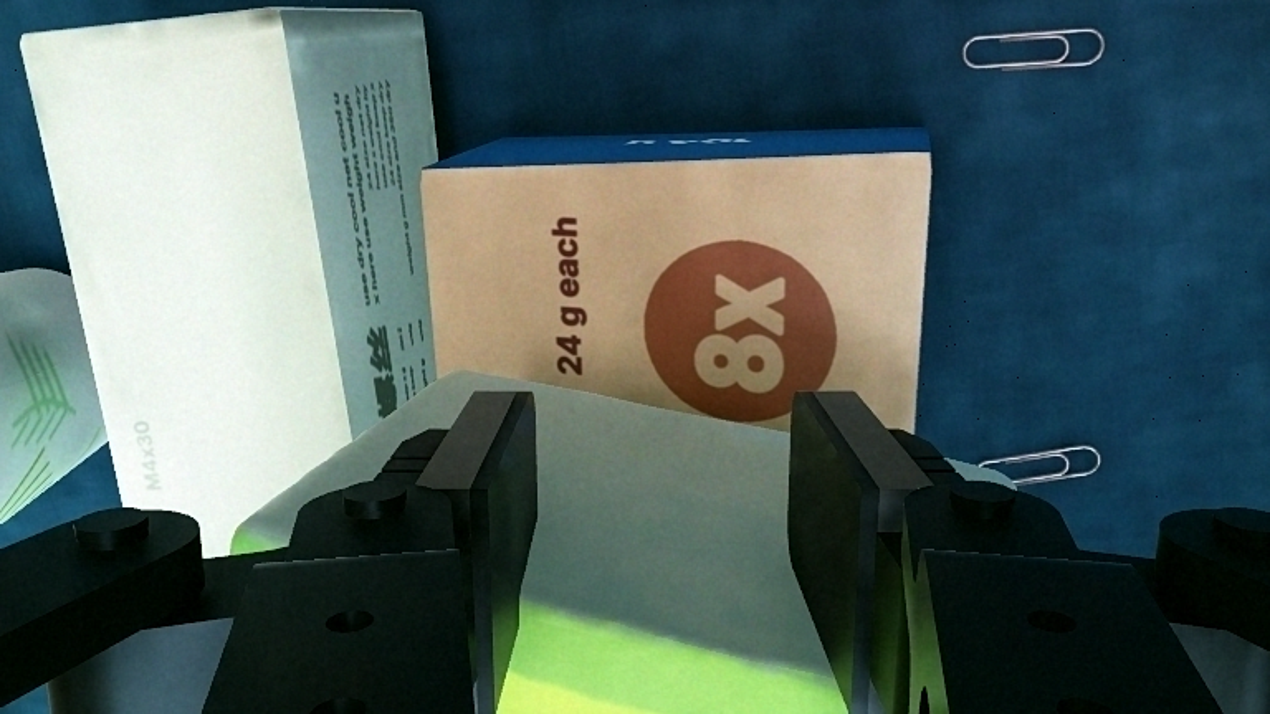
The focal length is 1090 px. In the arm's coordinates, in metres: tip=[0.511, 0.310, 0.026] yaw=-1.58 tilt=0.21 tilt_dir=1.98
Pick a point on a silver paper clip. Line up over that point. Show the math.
Silver paper clip: pixel (1021, 35)
Going straight down, the gripper lands at: (739, 301)
Offset right in the picture ≈ 0.053 m
Offset up in the picture ≈ 0.047 m
Picture right, in the arm's axes = (cos(yaw), sin(yaw)) = (cos(-1.58), sin(-1.58)) = (-0.009, -1.000)
Picture up, in the arm's axes = (-sin(yaw), cos(yaw)) = (1.000, -0.009)
Move = offset right × picture right + offset up × picture up = 0.053 × (-0.009, -1.000) + 0.047 × (1.000, -0.009) = (0.047, -0.053) m
New position = tip + move = (0.511, 0.310) + (0.047, -0.053) = (0.558, 0.257) m
Length of the move = √(0.047² + (-0.053)²) = 0.071 m
Already lined up (within 0.02 m)? 0.071 ≥ 0.02, so no
